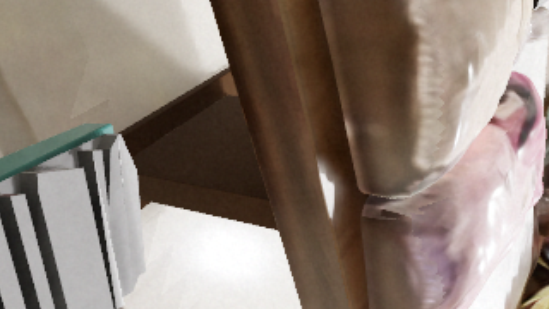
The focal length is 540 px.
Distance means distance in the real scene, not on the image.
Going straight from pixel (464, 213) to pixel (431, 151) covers 53 mm.
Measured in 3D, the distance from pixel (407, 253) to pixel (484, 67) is 101 mm.
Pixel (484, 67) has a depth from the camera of 231 mm.
